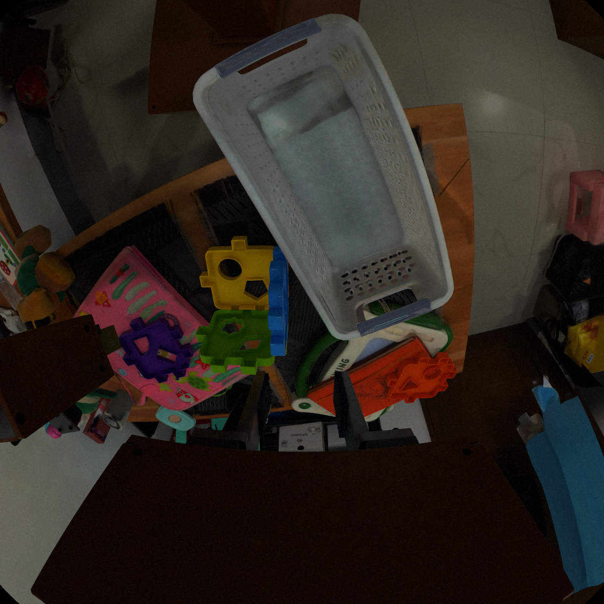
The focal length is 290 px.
The z-distance from the camera to the brown plush toy near column 52, row 273 is 329 millimeters.
The actual distance between the brown plush toy near column 52, row 273 and the point at column 264, row 72 is close to 420 millimeters.
The estimated depth of the point at column 249, row 54 from the camera is 139 millimeters.
The camera depth at the white plastic basket near column 314, row 146 is 284 millimeters.
The white plastic basket near column 314, row 146 lies at a distance from the purple plastic toy near column 158, row 339 of about 354 millimeters.
The distance from the camera to the orange plastic toy near column 423, row 390 comes out to 471 millimeters.
